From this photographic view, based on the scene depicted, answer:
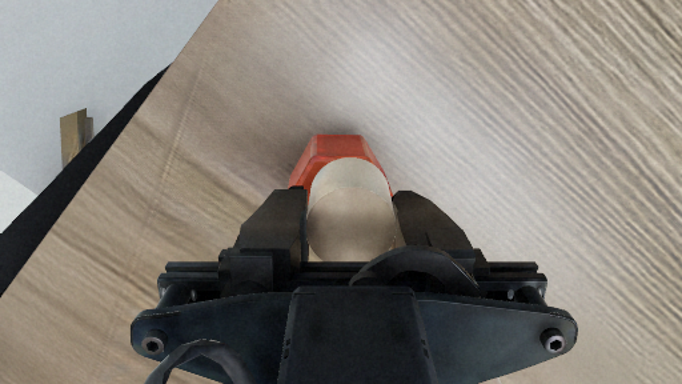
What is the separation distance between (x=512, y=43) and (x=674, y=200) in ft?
0.365

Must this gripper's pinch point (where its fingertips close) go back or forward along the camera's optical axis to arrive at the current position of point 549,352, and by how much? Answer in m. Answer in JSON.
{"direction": "back", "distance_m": 0.063}

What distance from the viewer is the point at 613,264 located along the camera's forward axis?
266 millimetres

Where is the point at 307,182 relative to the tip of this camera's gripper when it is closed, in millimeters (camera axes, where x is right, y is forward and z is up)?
(-16, 19, 14)

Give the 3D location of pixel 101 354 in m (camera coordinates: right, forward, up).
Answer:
(-0.120, 0.273, -0.082)

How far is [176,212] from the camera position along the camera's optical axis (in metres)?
0.250

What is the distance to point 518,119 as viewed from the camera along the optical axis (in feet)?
0.793

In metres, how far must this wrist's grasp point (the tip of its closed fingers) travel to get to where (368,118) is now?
0.068

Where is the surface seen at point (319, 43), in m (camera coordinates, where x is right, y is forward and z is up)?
(-0.009, 0.229, 0.063)

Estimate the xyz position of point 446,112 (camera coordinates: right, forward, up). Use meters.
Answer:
(0.047, 0.240, 0.035)

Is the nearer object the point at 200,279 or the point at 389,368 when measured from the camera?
the point at 389,368

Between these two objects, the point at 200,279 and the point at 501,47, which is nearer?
the point at 200,279

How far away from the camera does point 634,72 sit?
0.237m

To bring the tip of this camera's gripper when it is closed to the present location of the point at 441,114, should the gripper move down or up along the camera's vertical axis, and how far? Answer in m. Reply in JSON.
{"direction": "up", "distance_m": 0.044}

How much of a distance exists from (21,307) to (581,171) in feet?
0.900

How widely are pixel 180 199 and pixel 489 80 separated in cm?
14.8

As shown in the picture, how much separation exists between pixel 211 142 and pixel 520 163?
140 millimetres

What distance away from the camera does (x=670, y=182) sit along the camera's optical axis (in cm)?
25.3

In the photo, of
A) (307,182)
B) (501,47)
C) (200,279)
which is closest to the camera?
(200,279)

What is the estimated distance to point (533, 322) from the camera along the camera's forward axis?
0.124 m

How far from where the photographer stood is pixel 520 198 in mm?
253

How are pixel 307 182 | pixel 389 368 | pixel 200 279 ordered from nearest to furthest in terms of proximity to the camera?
1. pixel 389 368
2. pixel 200 279
3. pixel 307 182

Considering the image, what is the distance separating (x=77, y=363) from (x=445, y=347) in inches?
8.74

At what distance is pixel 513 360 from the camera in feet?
0.418

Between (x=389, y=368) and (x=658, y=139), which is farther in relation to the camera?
(x=658, y=139)

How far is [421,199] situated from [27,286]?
19.9 cm

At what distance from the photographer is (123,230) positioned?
0.252 m
